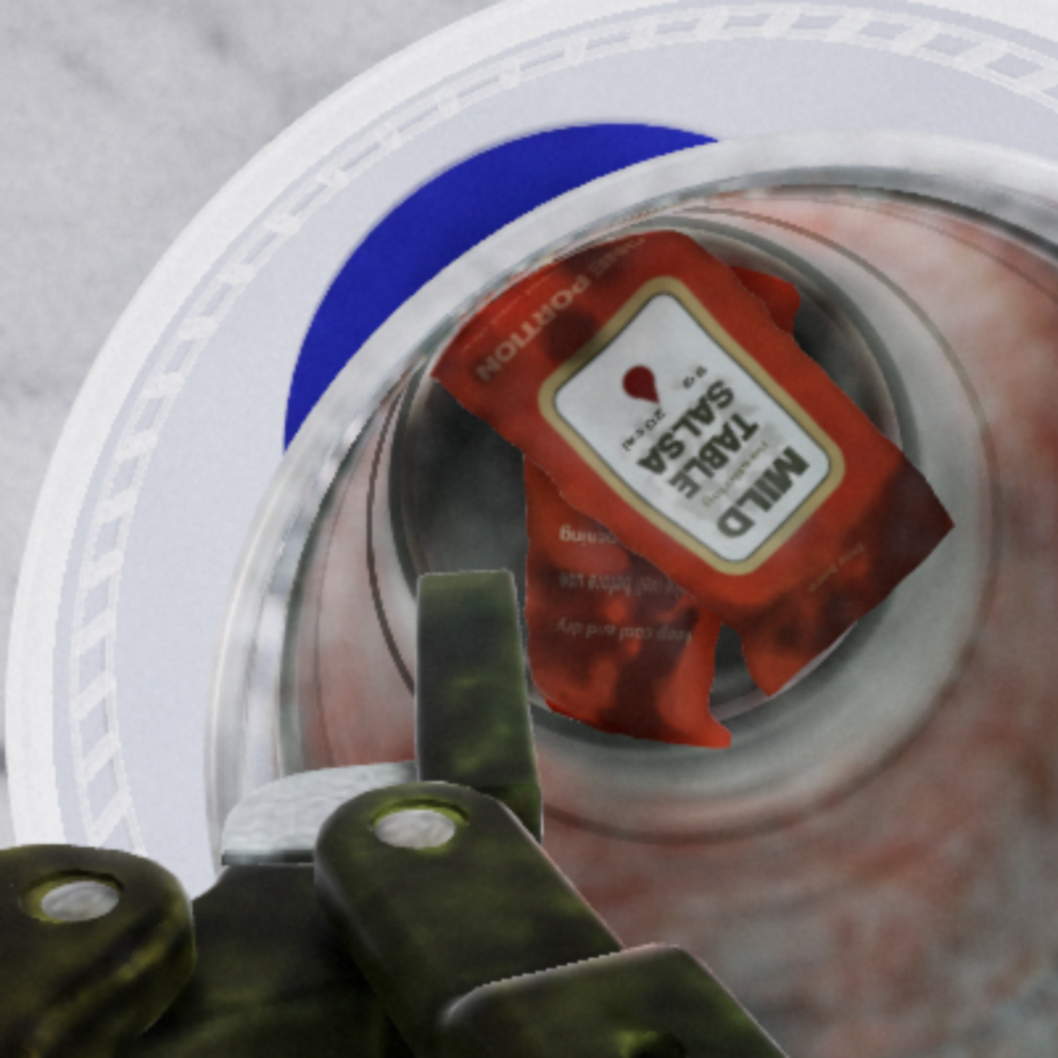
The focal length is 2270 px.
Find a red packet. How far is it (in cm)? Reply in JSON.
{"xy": [626, 431], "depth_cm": 26.8}
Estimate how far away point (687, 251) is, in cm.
26.5
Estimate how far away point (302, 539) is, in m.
0.177
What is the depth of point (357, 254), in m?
0.282
